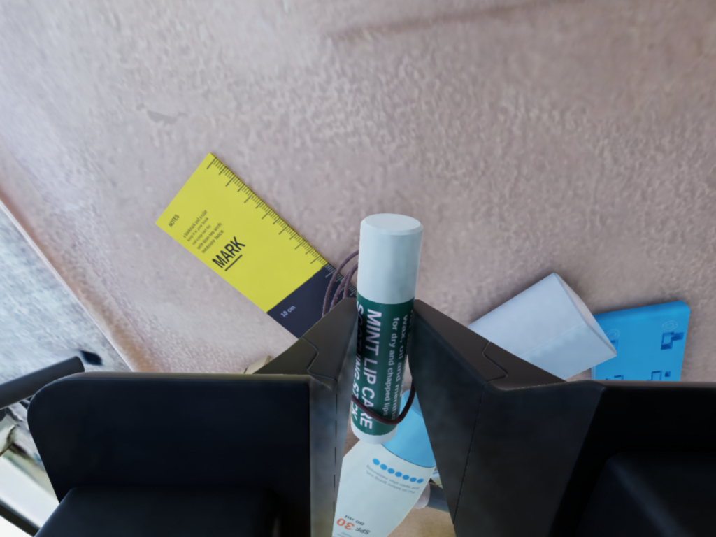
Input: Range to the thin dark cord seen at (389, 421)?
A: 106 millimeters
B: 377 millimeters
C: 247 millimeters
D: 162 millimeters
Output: A
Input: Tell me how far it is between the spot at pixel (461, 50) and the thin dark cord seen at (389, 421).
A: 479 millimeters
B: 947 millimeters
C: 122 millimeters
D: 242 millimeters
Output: C
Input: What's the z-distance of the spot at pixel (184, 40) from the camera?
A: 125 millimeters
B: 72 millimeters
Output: A
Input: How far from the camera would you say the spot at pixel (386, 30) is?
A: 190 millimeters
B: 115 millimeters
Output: B
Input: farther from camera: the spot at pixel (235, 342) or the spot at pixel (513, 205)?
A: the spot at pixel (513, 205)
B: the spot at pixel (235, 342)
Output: B
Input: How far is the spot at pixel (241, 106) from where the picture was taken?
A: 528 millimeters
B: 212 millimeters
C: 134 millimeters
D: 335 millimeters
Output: C
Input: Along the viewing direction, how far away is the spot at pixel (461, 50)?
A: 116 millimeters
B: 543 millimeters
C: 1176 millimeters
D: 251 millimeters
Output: A
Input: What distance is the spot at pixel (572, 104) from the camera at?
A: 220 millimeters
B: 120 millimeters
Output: B
